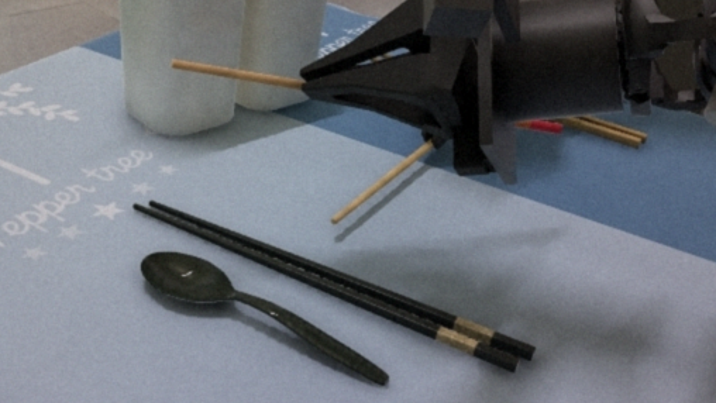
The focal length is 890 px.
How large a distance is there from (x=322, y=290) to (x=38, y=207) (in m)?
0.170

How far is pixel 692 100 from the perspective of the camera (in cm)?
42.3

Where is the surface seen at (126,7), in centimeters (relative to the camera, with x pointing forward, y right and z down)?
(56.8, -14.8, -12.4)

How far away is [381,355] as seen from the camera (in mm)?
434

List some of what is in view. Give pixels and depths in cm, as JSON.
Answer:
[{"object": "plain wooden chopstick", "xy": [579, 123], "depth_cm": 68.9}, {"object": "black spoon", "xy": [193, 271], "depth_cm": 46.4}, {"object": "black chopstick", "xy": [386, 313], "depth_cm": 45.5}]

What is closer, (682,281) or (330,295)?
(330,295)

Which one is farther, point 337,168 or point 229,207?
point 337,168

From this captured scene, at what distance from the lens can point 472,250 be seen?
0.526m

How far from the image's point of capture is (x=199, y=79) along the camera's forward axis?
0.581 m

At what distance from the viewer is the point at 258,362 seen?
0.418 m

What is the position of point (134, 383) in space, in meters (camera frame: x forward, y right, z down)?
(0.395, -0.099, 0.081)

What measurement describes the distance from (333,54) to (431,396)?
17.0cm

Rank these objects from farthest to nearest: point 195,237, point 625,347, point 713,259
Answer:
point 713,259, point 195,237, point 625,347

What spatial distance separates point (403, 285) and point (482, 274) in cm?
5.0

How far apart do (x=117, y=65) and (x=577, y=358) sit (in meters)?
0.417

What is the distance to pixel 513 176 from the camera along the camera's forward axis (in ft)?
1.406

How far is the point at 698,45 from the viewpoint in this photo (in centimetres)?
41.0

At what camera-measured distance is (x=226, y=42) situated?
583mm
